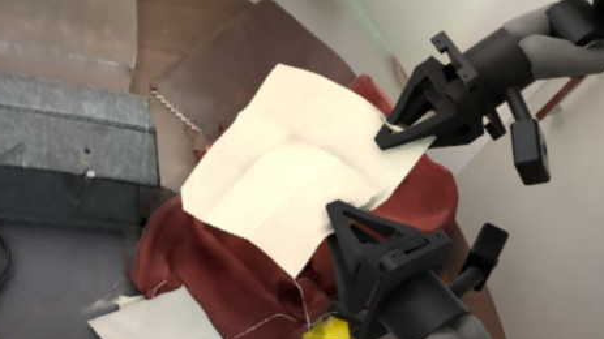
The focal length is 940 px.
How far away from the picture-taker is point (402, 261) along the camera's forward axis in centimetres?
69.5

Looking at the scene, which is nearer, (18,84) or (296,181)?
(296,181)

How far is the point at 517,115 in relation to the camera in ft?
2.58

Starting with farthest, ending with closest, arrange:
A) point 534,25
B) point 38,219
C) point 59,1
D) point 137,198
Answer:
point 59,1, point 137,198, point 38,219, point 534,25

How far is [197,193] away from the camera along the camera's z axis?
83.6 centimetres

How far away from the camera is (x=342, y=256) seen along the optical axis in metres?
0.77

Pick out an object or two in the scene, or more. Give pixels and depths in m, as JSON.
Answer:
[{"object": "grey case", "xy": [33, 157], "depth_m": 0.837}]

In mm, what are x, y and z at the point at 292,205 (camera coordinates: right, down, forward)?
(-8, 30, 793)

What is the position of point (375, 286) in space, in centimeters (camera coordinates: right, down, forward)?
(5.5, 8.9, 71.2)

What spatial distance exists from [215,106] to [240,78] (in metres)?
0.06

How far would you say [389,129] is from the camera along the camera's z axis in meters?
0.83

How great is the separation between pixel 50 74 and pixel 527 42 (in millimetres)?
474

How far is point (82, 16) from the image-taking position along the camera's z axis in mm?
1013

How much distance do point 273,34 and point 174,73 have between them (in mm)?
158

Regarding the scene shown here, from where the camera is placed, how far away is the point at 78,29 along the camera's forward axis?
3.283 ft

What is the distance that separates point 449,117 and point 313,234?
0.15 meters

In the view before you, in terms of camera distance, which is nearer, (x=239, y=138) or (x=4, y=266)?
(x=4, y=266)

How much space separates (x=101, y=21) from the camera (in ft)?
3.35
